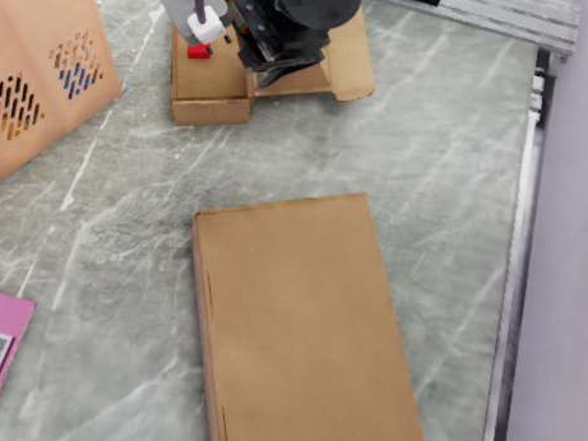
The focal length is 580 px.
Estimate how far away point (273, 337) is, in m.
0.560
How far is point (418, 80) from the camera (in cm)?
76.8
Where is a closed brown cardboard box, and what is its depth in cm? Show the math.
Location: (283, 407)
Edge pixels: (201, 351), (397, 322)
Size in pixels = sqrt((397 - 201)^2 + (351 - 322)^2) = 198 px
Physical size ≈ 19.3 cm
Distance from the camera = focal length * physical size / size in pixels = 580 * 19.3 / 198 = 56.5 cm
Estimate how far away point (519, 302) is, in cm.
70.3
